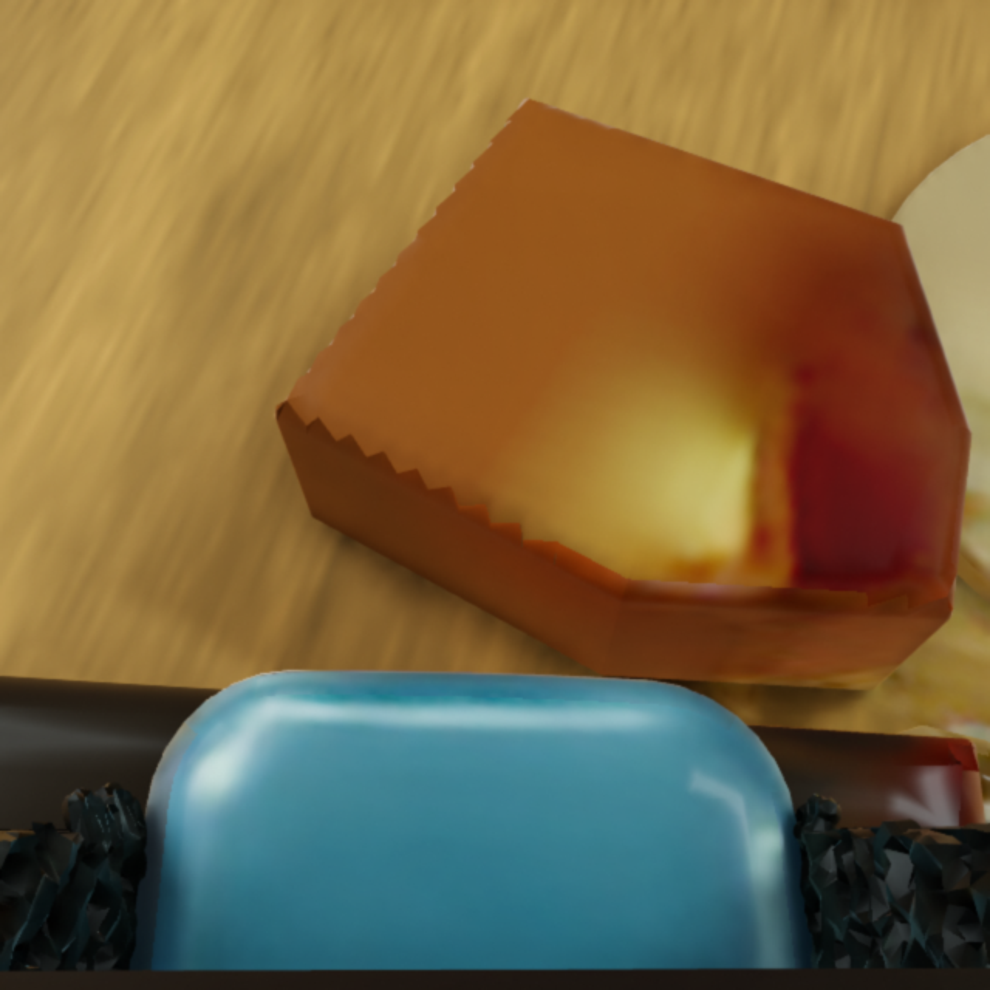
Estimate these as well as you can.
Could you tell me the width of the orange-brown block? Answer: 100 millimeters
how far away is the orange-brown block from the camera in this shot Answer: 184 millimeters
